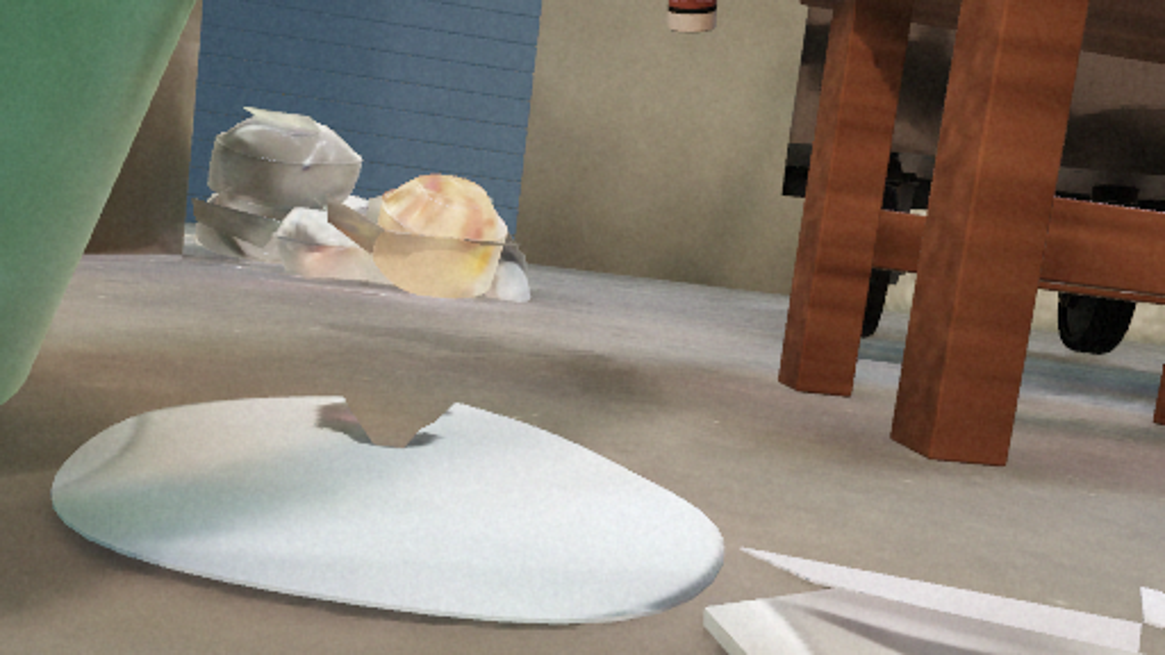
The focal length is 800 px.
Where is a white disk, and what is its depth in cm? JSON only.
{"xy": [376, 544], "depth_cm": 18.8}
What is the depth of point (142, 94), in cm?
18.8
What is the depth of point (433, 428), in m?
0.304
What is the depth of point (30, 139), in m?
0.144
